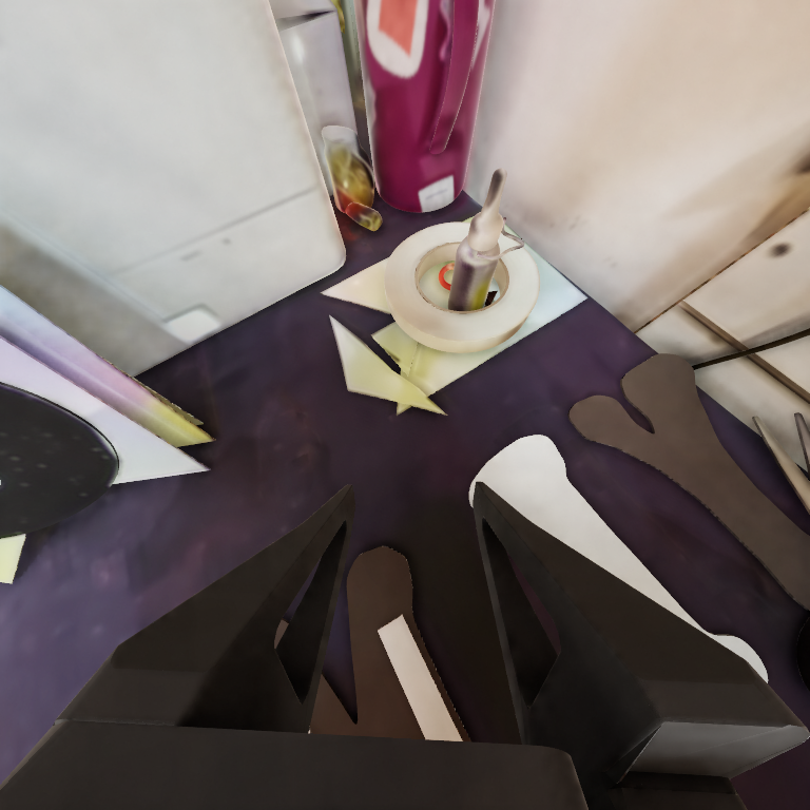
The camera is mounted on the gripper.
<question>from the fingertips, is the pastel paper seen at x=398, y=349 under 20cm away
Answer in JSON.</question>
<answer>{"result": true}</answer>
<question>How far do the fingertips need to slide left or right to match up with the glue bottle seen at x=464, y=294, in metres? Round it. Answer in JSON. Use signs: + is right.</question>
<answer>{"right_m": 0.04}</answer>
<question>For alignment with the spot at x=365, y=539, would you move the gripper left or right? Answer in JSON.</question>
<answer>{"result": "left"}</answer>
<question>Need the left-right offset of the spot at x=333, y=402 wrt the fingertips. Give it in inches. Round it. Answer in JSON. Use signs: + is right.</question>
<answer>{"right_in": -3}</answer>
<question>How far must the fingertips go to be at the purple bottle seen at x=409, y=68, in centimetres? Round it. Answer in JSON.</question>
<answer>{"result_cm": 30}</answer>
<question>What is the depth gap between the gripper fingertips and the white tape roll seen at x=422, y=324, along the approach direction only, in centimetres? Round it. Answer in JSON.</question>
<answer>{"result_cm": 13}</answer>
